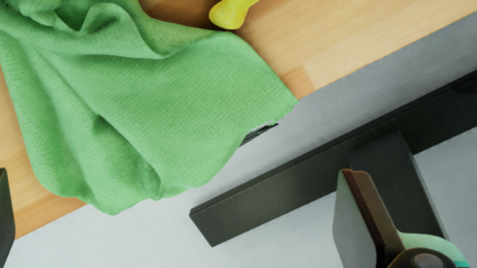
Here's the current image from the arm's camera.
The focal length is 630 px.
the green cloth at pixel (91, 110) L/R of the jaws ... Left
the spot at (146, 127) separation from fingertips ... 0.117 metres
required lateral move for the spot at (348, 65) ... Right
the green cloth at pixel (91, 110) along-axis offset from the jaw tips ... 0.120 metres
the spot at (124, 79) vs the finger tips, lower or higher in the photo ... Higher
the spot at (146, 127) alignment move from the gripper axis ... Left: 0.015 metres / down: 0.035 metres
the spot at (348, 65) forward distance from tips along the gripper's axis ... 0.131 metres
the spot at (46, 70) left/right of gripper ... Left
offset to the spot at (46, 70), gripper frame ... Left: 0.065 metres / down: 0.014 metres / forward: 0.131 metres
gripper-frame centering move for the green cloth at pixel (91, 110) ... Left: 0.042 metres / down: 0.030 metres
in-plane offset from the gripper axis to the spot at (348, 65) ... Right: 0.081 metres / down: 0.011 metres
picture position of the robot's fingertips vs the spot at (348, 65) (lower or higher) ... Lower
